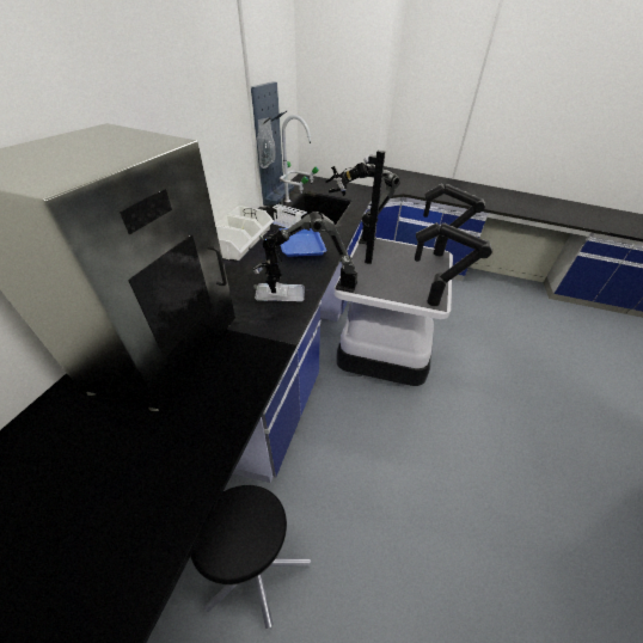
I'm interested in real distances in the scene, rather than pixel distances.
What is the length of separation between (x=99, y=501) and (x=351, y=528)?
1136 mm

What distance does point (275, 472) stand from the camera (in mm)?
1685

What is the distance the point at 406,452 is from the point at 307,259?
1.347 meters

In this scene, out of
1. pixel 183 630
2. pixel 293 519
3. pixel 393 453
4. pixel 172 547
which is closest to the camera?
pixel 172 547

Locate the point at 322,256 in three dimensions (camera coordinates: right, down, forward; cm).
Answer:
(4.8, -38.2, 216.8)

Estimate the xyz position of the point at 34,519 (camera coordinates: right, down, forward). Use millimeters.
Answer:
(-772, 560, 962)

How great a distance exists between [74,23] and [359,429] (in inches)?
81.19

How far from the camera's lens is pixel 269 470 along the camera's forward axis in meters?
1.673

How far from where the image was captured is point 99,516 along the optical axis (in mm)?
959

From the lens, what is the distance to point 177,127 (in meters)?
1.774

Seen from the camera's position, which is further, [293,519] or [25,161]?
[293,519]

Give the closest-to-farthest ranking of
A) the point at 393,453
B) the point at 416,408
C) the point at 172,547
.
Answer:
the point at 172,547, the point at 393,453, the point at 416,408

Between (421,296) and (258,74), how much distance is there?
1.791 m

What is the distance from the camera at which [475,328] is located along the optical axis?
9.416 feet

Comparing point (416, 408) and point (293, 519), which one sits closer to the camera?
point (293, 519)

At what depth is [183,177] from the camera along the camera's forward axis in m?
1.134

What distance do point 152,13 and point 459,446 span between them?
8.336 ft

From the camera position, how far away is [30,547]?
90.5 cm

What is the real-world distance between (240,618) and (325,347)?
68.79 inches

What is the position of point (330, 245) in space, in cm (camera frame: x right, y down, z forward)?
(10.7, -47.5, 228.5)

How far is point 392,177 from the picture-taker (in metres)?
2.108

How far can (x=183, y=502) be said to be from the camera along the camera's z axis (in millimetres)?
981

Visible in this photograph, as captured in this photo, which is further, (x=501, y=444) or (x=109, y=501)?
(x=501, y=444)
